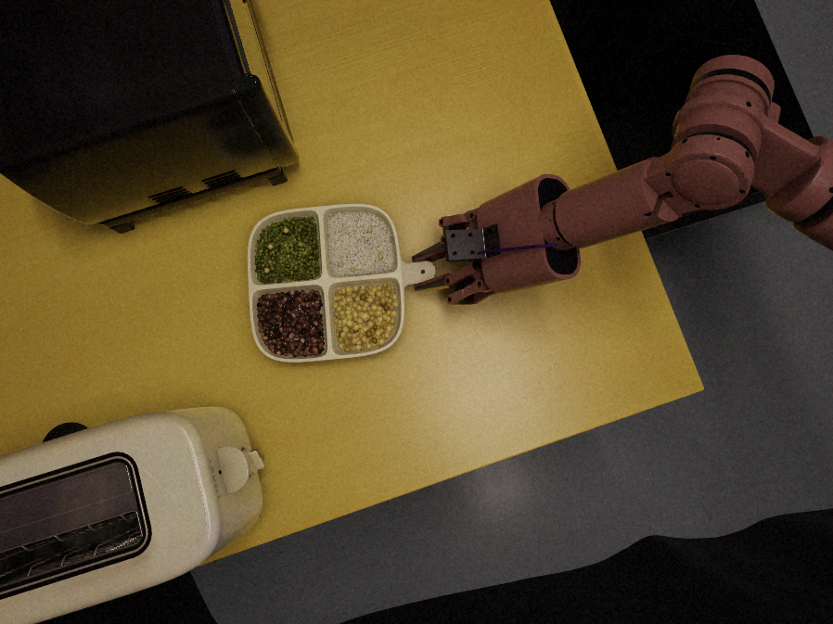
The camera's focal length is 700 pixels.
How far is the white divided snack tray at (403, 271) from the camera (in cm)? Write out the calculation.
Real size ≈ 19.6 cm
Opposite edges: (248, 289), (435, 273)
Size in the image = √((435 - 248)² + (289 - 273)²) = 188 px
Depth = focal length × real size / size in the image = 700 × 19.6 / 188 = 73.0 cm
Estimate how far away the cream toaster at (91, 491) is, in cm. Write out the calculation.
Real size ≈ 13.5 cm
Opposite edges: (73, 433), (124, 595)
Size in the image = √((124 - 73)² + (595 - 433)²) = 170 px
Depth = focal length × real size / size in the image = 700 × 13.5 / 170 = 55.6 cm
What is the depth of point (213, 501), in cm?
56.9
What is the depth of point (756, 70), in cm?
48.7
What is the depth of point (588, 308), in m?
0.755
